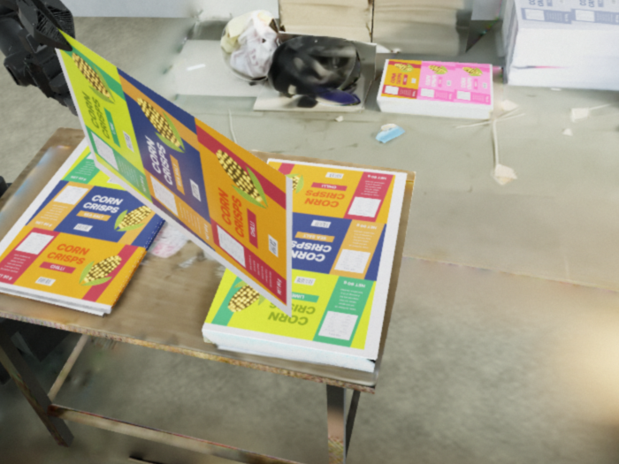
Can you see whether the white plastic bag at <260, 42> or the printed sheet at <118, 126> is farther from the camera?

The white plastic bag, I'd say.

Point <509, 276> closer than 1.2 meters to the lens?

No

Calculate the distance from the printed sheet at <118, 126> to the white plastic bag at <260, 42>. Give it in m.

They're about 2.14 meters apart.

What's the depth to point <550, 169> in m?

2.51 meters from the camera.

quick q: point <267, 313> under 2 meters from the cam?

Yes

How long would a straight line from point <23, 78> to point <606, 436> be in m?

1.74 meters

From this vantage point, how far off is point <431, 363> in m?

I'd say 1.92 meters.

